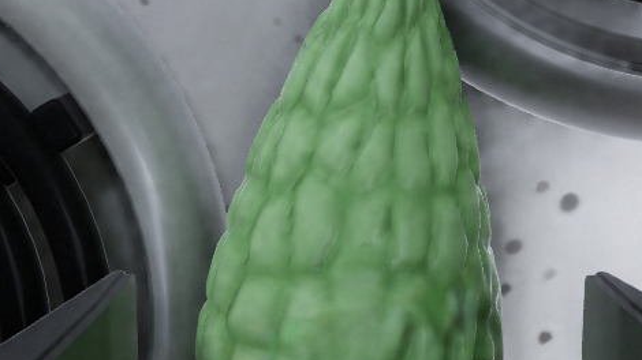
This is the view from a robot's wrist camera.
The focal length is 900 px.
(1) For a student exercise: find the displacement, in the gripper frame, from the fingertips to the point at (12,60). No need to be exact.
Solution: 5cm to the left, 3cm up, 2cm forward
(2) How far do the arm's fingertips sit from the point at (8,233)? No need to be exact.
Solution: 5cm
(3) Say whether the point at (52,160) is less than 7.3cm from the pincer tips.
Solution: yes
